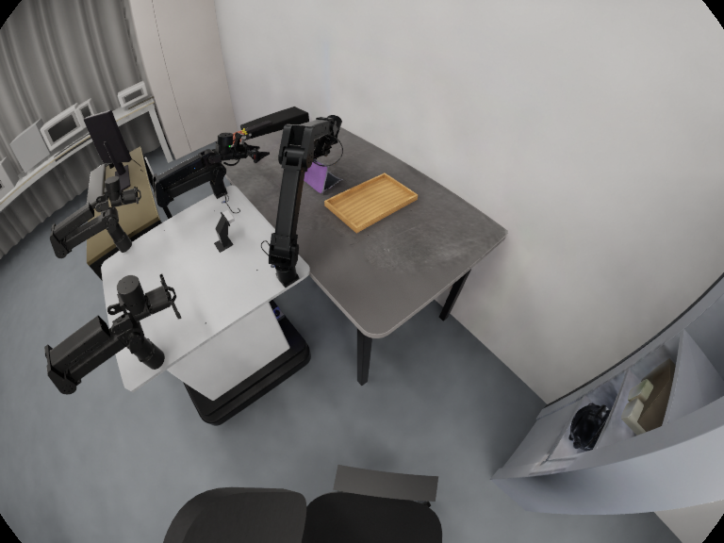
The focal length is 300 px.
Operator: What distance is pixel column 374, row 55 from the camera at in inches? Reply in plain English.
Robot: Somewhere near 43.7 inches.
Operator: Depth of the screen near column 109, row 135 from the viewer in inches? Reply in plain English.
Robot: Its depth is about 44.6 inches.
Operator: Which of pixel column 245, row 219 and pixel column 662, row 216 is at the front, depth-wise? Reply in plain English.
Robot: Pixel column 662, row 216 is closer to the camera.
